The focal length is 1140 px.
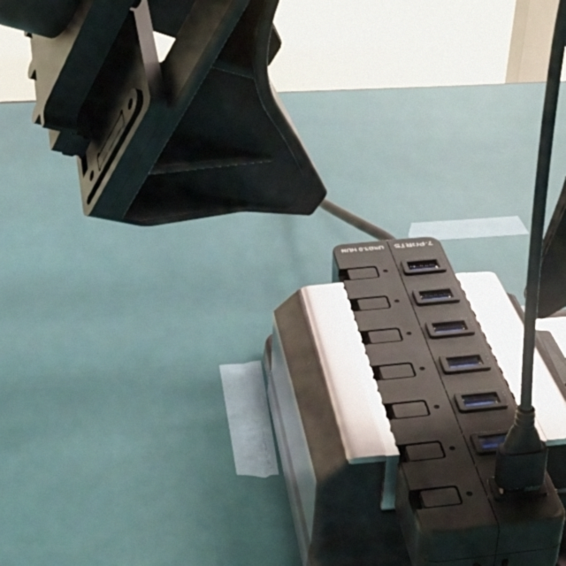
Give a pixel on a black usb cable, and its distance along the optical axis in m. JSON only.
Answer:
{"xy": [539, 229], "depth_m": 0.319}

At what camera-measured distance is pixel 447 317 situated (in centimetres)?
43.4

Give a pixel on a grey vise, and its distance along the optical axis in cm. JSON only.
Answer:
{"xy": [338, 407], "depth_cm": 39.2}

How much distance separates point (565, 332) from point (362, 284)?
90 mm

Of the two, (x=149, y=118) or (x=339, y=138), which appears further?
(x=339, y=138)

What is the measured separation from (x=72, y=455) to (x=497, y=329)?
17.3cm

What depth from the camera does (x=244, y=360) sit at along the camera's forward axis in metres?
0.503

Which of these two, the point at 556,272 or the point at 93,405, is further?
the point at 93,405

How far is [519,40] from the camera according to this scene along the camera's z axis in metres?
1.968

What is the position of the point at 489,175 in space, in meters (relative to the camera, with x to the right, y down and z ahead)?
(0.117, -0.061, 0.645)

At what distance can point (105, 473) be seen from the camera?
17.43 inches

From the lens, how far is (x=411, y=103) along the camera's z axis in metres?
0.721

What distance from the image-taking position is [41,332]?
0.517 metres

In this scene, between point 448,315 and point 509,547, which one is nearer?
point 509,547

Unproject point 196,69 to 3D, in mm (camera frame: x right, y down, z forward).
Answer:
(-23, -56, 299)

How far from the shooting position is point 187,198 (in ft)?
1.178

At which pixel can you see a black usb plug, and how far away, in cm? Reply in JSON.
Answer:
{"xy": [530, 455], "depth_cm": 34.9}

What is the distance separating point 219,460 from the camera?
0.450m

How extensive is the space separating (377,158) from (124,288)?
18.8 centimetres

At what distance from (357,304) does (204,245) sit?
15.5cm
